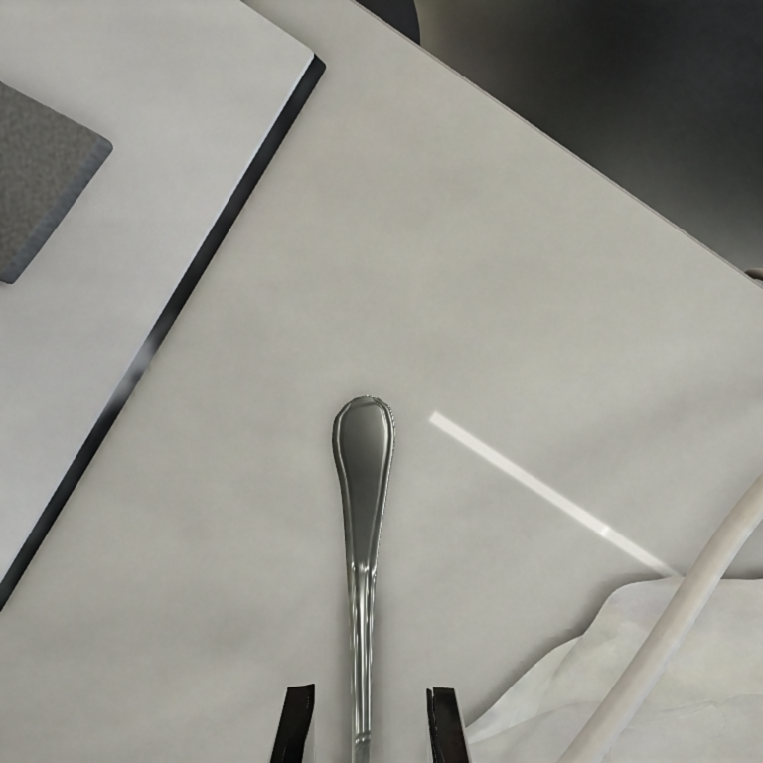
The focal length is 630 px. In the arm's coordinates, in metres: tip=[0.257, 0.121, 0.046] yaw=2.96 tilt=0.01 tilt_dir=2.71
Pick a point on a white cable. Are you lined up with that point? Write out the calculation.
White cable: at (684, 605)
Spot straight below the gripper: (371, 606)
Offset right in the picture ~ 0.086 m
Offset up in the picture ~ 0.025 m
Picture right, in the arm's axes = (cos(yaw), sin(yaw)) = (cos(2.96), sin(2.96)) = (-0.984, 0.181)
Picture up, in the arm's axes = (-sin(yaw), cos(yaw)) = (-0.181, -0.984)
Move = offset right * picture right + offset up * picture up = 0.086 * (-0.984, 0.181) + 0.025 * (-0.181, -0.984) = (-0.089, -0.009) m
Target = tip + move = (0.257, 0.121) + (-0.089, -0.009) = (0.168, 0.112) m
Length of the move = sqrt((-0.089)**2 + (-0.009)**2) = 0.089 m
Lined up (within 0.02 m)? 0.089 >= 0.02, so no
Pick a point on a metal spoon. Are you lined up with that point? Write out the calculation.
Metal spoon: at (365, 474)
Spot straight below the gripper: (371, 606)
Offset right in the picture ~ -0.002 m
Offset up in the picture ~ 0.047 m
Picture right, in the arm's axes = (cos(yaw), sin(yaw)) = (cos(2.96), sin(2.96)) = (-0.984, 0.181)
Picture up, in the arm's axes = (-sin(yaw), cos(yaw)) = (-0.181, -0.984)
Move = offset right * picture right + offset up * picture up = -0.002 * (-0.984, 0.181) + 0.047 * (-0.181, -0.984) = (-0.007, -0.047) m
Target = tip + move = (0.257, 0.121) + (-0.007, -0.047) = (0.250, 0.074) m
Length of the move = sqrt((-0.007)**2 + (-0.047)**2) = 0.048 m
Lined up (within 0.02 m)? 0.048 >= 0.02, so no
